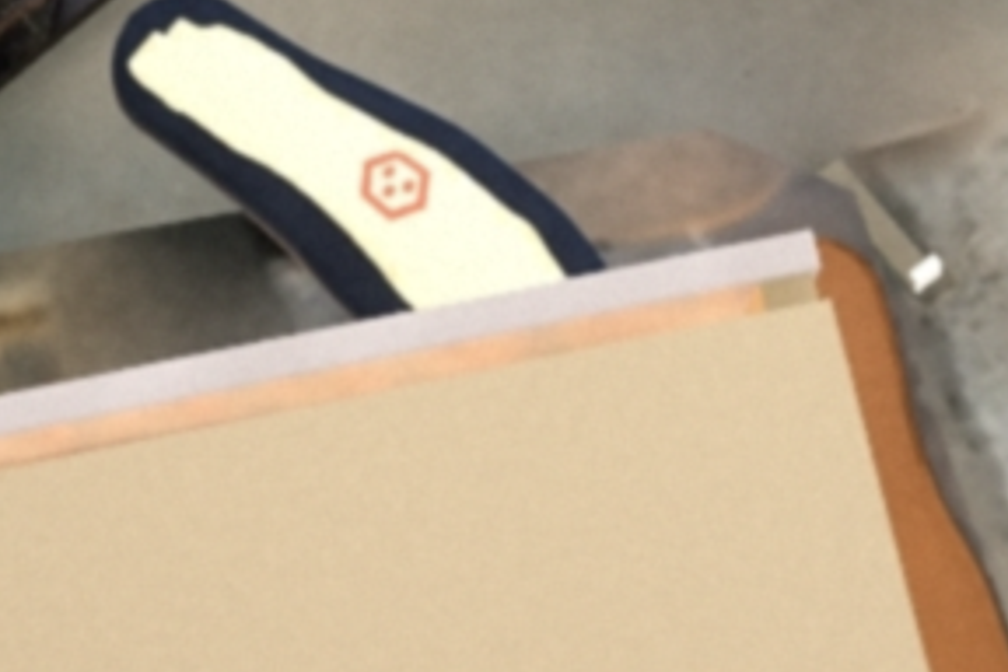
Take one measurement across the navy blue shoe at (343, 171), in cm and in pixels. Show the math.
Actual size ≈ 7.7 cm
Endpoints: (283, 244), (405, 98)
Apparent size = √((405 - 283)² + (244 - 98)²) = 190 px
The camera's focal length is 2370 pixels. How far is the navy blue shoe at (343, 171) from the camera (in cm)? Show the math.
Depth = focal length × actual size / apparent size = 2370 × 7.7 / 190 = 96.0 cm
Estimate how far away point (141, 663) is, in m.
0.480
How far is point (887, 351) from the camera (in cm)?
95.8
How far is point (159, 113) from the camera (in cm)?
96.3
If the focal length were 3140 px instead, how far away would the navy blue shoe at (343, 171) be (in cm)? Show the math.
Depth = focal length × actual size / apparent size = 3140 × 7.7 / 190 = 127.3 cm
